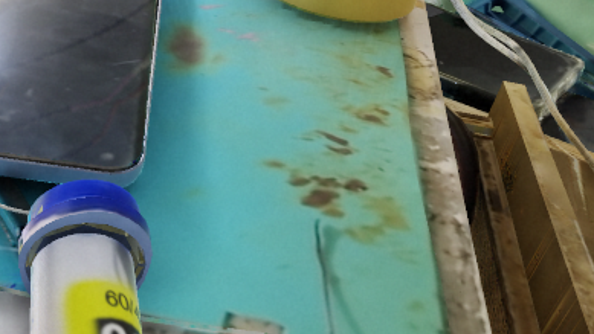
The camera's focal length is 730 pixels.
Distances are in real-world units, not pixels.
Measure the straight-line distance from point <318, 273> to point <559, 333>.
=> around 0.125 meters
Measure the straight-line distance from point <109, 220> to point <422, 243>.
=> around 0.088 meters
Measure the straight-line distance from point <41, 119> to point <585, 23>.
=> around 0.525 meters
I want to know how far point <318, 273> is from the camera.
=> around 0.172 meters
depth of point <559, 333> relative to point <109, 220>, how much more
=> around 0.126 meters
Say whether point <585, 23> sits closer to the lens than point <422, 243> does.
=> no
